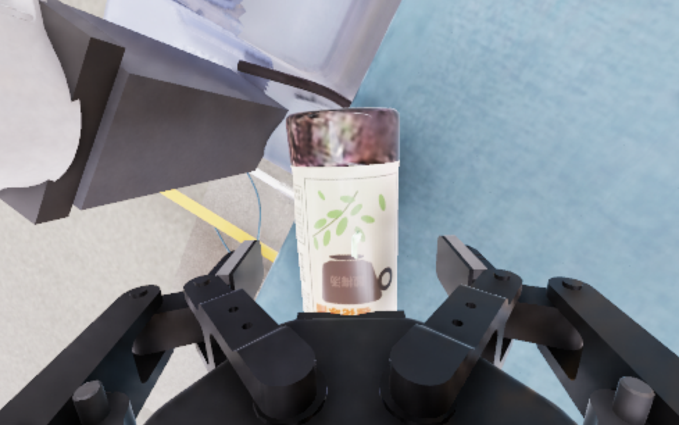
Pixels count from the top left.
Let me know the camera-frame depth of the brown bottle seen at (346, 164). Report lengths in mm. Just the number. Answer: 154
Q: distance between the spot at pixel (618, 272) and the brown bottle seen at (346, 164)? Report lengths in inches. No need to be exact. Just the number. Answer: 8
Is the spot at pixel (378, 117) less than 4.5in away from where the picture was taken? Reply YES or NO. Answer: NO
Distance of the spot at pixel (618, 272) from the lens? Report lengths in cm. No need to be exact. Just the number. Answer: 20
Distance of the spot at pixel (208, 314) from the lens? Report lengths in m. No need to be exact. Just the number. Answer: 0.08
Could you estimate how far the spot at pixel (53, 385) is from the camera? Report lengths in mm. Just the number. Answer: 64
